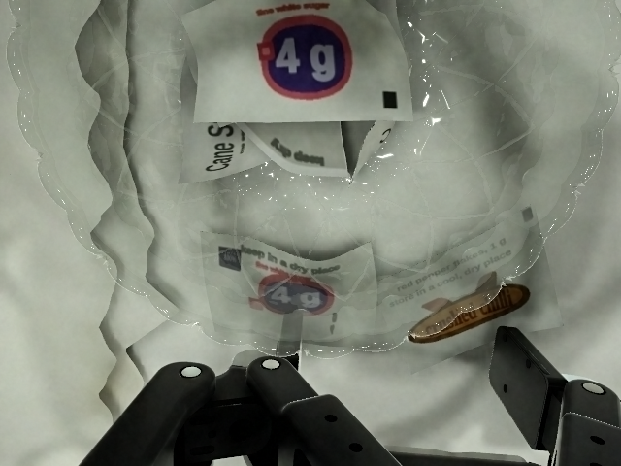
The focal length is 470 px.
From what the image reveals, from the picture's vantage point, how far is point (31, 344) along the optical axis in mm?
159

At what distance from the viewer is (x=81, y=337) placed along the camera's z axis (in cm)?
15.8

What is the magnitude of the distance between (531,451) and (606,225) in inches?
3.63

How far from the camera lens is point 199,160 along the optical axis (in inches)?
5.37

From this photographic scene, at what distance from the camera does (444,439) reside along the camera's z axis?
181 mm

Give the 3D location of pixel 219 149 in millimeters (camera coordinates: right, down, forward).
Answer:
(-26, -25, 136)

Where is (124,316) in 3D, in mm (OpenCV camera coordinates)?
(-64, 29, 160)

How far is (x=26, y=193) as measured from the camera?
145 millimetres

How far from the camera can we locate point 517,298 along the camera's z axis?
16.3 centimetres

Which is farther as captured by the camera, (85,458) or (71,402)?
(71,402)

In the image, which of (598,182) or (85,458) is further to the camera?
(598,182)

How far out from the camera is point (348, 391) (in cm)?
17.5

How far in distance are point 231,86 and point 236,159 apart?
2.1 cm

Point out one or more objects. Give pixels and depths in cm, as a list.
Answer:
- small packet (306, 62): 12.4 cm

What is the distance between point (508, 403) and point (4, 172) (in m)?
0.172

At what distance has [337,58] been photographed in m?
0.123

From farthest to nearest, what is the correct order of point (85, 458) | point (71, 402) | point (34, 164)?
point (71, 402) → point (34, 164) → point (85, 458)

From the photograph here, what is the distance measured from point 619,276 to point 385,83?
114 millimetres
